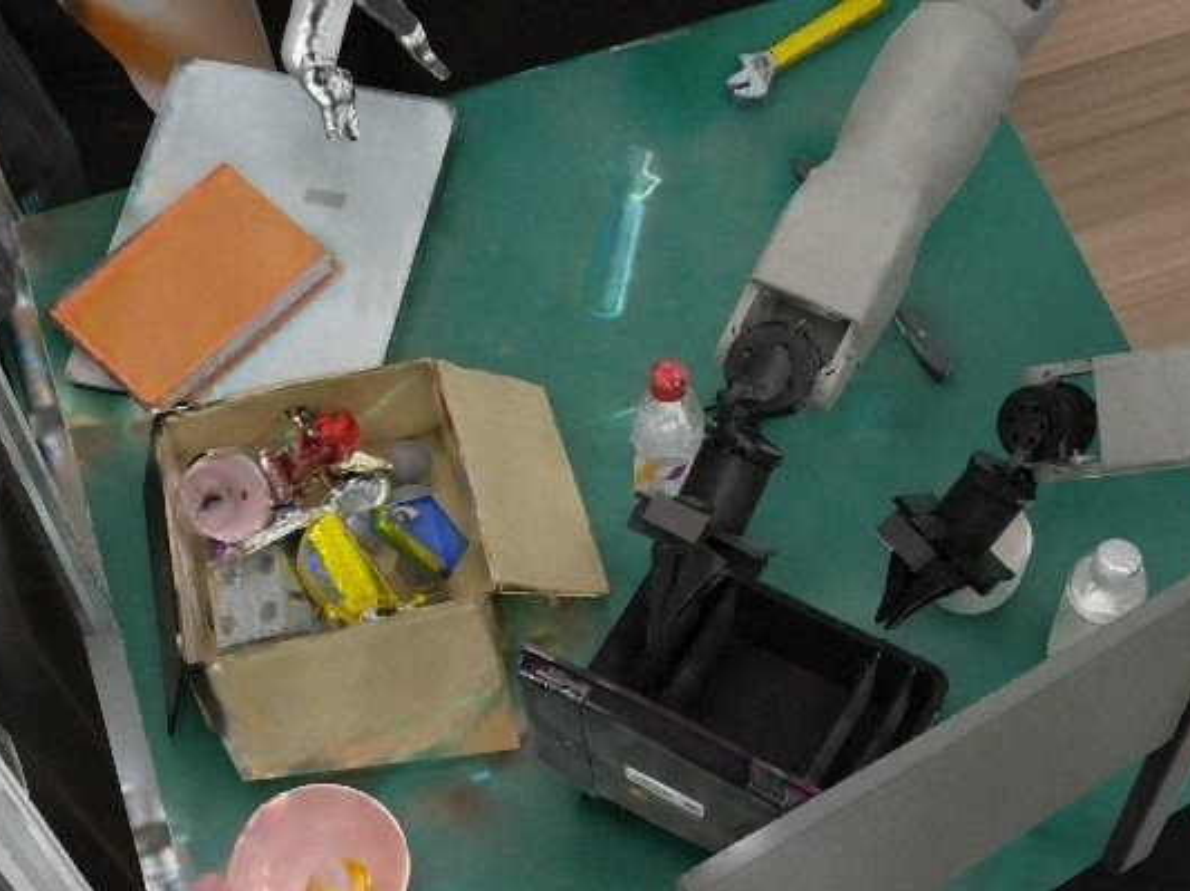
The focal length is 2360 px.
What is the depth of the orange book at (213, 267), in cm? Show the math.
Real size: about 23.3 cm
Edges: (96, 364), (282, 212)
Apparent size = sqrt((282 - 96)^2 + (364 - 212)^2) = 240 px
Depth = focal length * real size / apparent size = 2360 * 23.3 / 240 = 229.1 cm
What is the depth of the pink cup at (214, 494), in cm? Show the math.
Real size: about 8.3 cm
Edges: (174, 494), (269, 494)
Apparent size = 269 - 174 = 95 px
Depth = focal length * real size / apparent size = 2360 * 8.3 / 95 = 206.2 cm
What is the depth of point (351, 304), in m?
2.223
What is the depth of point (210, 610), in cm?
206.1
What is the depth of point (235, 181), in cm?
225.2
